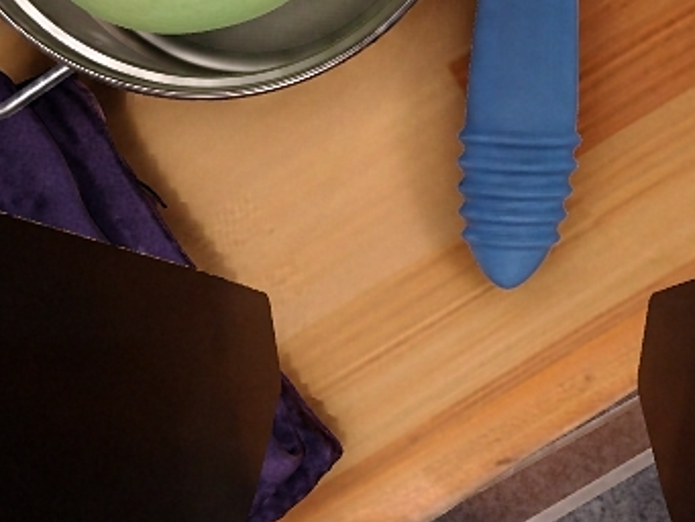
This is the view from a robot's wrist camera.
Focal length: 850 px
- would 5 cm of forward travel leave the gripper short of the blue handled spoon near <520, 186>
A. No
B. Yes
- B
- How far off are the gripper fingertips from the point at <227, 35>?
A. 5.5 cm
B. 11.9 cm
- B
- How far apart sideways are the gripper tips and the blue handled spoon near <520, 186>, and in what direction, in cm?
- right by 1.2 cm
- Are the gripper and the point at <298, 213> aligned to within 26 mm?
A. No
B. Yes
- A
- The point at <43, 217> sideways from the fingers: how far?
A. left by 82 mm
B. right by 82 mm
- A
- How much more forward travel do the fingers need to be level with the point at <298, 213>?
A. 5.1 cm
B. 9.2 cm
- B
